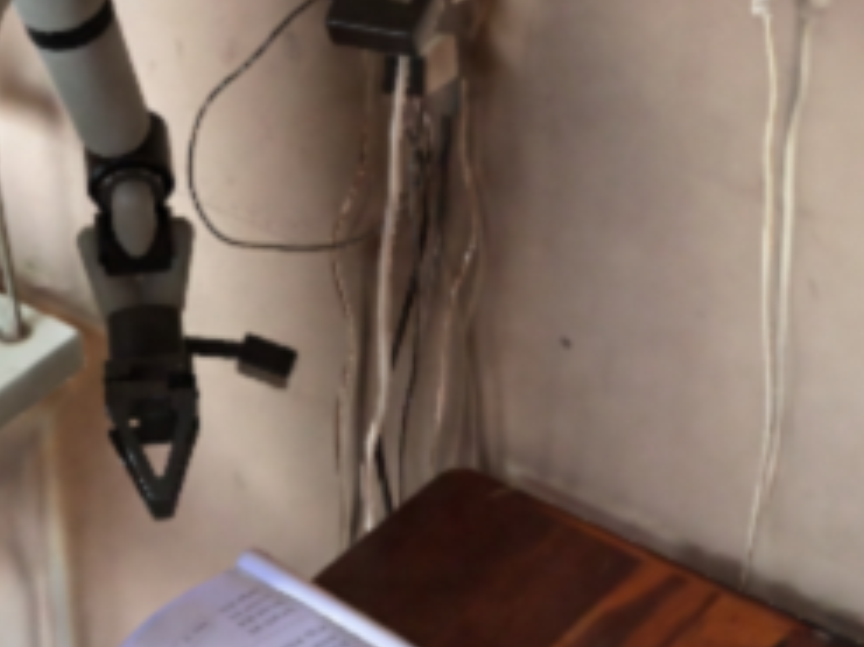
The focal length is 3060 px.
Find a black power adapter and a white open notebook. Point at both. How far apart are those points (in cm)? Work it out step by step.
Black power adapter: pixel (411, 19), depth: about 212.1 cm
White open notebook: pixel (257, 617), depth: about 219.1 cm
Offset in the image plane: about 44.1 cm
Depth offset = 219.1 - 212.1 = 7.0 cm
Total distance = sqrt(offset in the image plane^2 + depth offset^2) = sqrt(44.1^2 + 7.0^2) = 44.7 cm
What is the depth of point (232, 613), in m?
2.19
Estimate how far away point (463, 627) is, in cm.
222.5
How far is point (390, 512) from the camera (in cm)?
240.0
